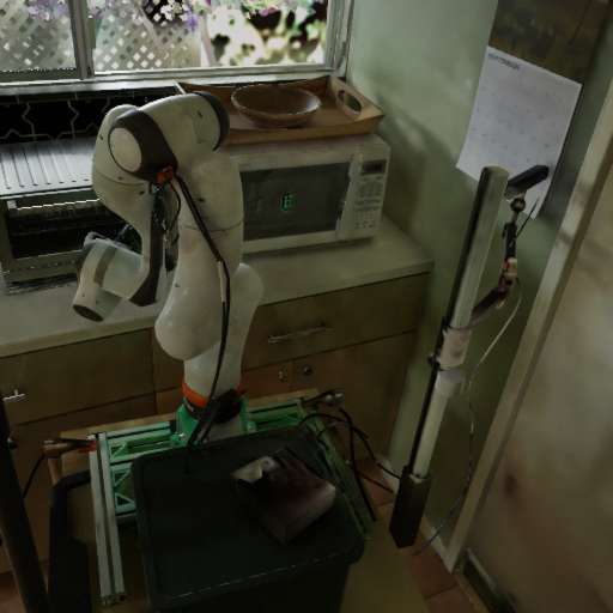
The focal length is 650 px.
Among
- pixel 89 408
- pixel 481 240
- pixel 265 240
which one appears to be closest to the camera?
pixel 481 240

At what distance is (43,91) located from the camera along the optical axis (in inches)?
70.97

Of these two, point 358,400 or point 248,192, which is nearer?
point 248,192

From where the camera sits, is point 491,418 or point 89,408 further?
point 491,418

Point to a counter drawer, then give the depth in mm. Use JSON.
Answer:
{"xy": [99, 368], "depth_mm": 1596}

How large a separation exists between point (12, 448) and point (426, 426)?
3.376 feet

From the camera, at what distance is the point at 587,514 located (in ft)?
5.062

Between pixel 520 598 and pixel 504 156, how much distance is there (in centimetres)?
123.3

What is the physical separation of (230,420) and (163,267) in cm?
33.8

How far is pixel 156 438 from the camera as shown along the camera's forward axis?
4.656 feet

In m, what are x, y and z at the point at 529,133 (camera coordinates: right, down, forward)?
(0.495, -0.384, 1.443)

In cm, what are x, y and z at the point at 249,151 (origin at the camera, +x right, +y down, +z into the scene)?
(-14.5, -39.6, 166.3)

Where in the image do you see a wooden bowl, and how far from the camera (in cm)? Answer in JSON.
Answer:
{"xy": [266, 107], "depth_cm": 187.0}

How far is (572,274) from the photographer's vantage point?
4.735ft

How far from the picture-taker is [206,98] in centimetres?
107.6

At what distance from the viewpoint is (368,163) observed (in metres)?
1.765

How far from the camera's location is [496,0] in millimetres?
1477

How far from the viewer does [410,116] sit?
1871mm

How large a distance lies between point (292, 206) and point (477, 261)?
86.6cm
